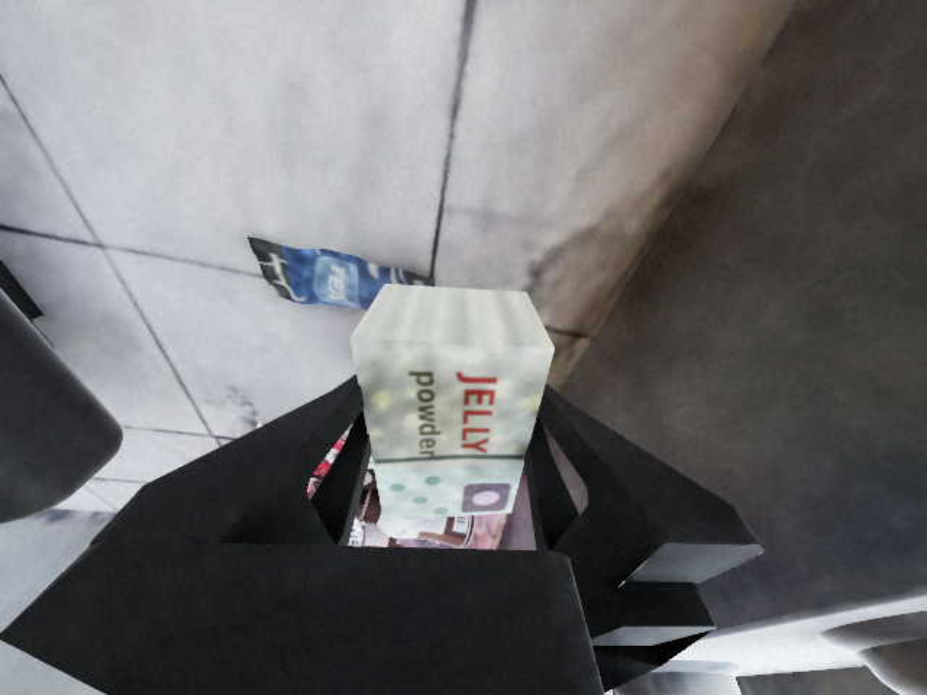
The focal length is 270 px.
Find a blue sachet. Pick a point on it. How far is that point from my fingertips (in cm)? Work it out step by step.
Where the fingertips would meet: at (453, 375), depth ~ 12.0 cm
Blue sachet: at (294, 277), depth ~ 17.7 cm
Forward = object depth - fingertip depth = 17.7 - 12.0 = 5.7 cm
Right of the fingertips ~ -10.6 cm
Down from the fingertips ~ -5.8 cm
Distance = sqrt(forward**2 + right**2 + down**2) = sqrt(5.7**2 + (-10.6)**2 + (-5.8)**2) = 13.4 cm
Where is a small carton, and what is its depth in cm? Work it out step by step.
Position in the image: (484, 400)
Opposite edges: (363, 404), (543, 392)
Apparent size = sqrt((543 - 363)**2 + (404 - 392)**2) = 180 px
Actual size ~ 6.0 cm
Distance from the camera = focal length * actual size / apparent size = 270 * 6.0 / 180 = 9.0 cm
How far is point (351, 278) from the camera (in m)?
0.175
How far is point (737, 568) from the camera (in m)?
0.098
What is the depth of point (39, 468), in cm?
15.1
